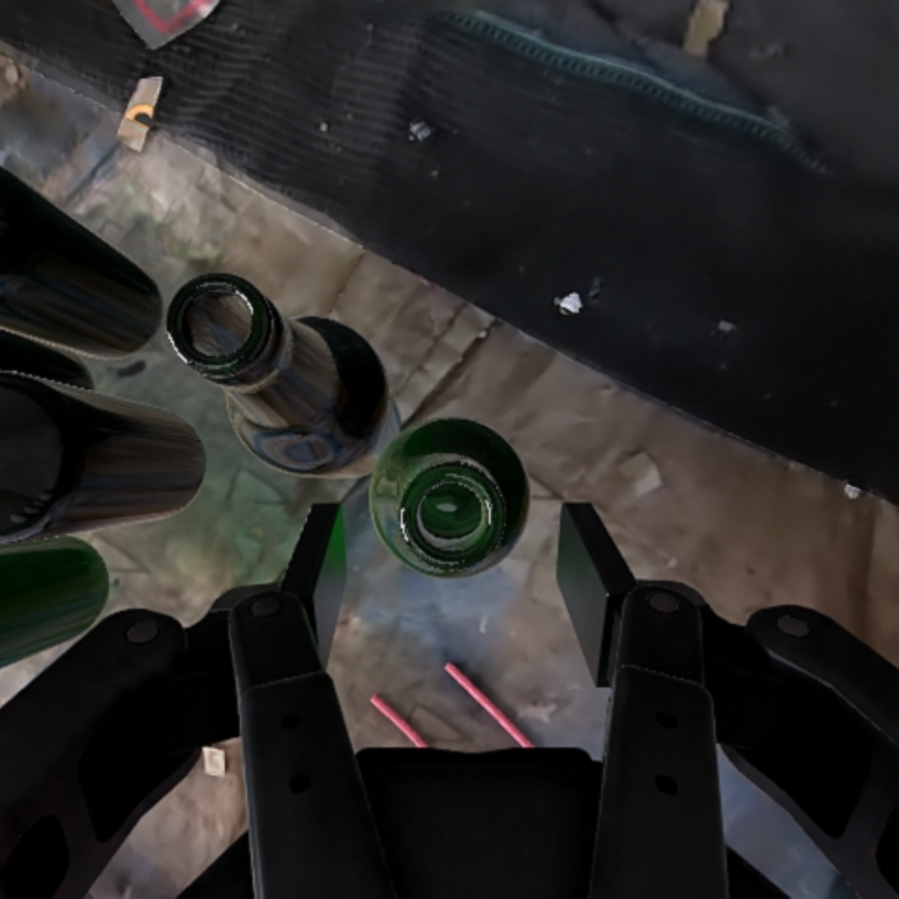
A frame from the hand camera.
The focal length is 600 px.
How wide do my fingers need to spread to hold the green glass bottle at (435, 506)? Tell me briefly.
The true width of the green glass bottle at (435, 506) is 6.6 centimeters.
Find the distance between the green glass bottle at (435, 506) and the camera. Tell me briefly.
The green glass bottle at (435, 506) lies at roughly 39.3 centimeters from the camera.
